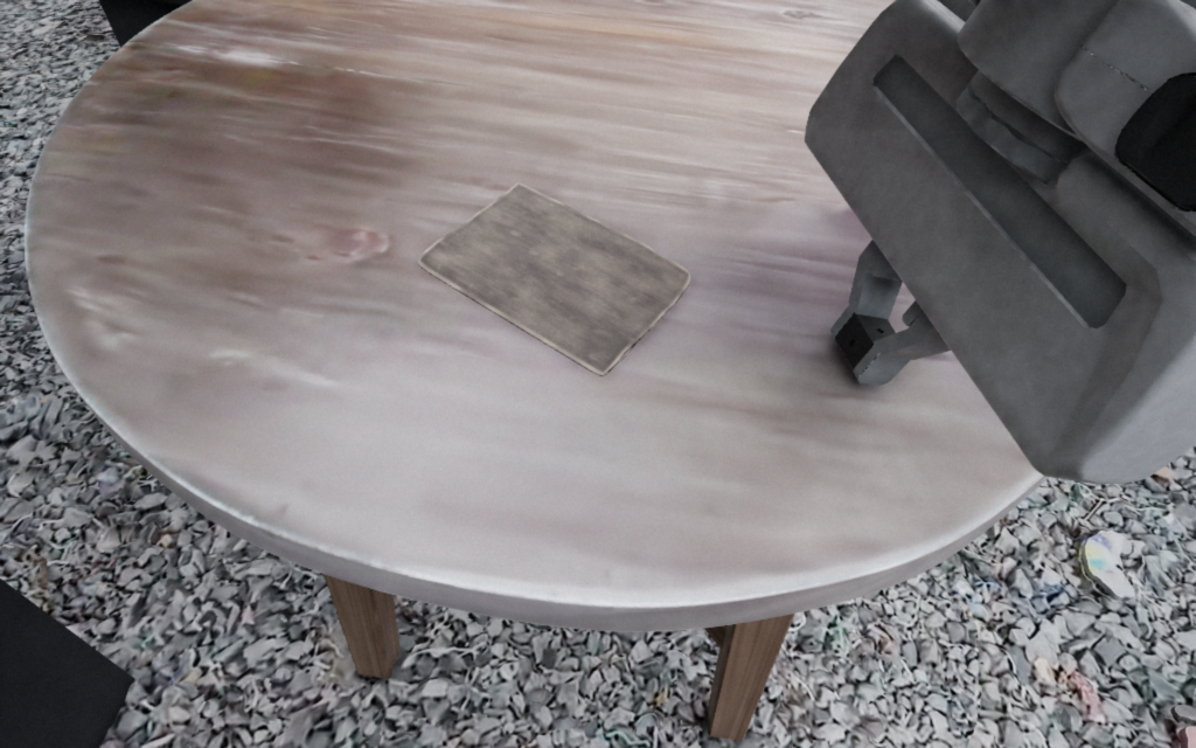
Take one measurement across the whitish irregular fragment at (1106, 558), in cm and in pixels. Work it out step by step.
True size ≈ 7.5 cm
Endpoints: (1105, 531), (1108, 593)
Size in pixels = √((1108 − 1105)² + (593 − 531)²) = 62 px
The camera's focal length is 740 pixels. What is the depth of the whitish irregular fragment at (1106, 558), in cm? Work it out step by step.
Depth = focal length × true size / size in pixels = 740 × 7.5 / 62 = 89.5 cm
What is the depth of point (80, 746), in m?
0.663
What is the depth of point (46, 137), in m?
1.369
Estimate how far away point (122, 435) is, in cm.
28.4
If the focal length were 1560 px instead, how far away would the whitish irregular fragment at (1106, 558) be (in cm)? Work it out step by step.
Depth = focal length × true size / size in pixels = 1560 × 7.5 / 62 = 188.7 cm
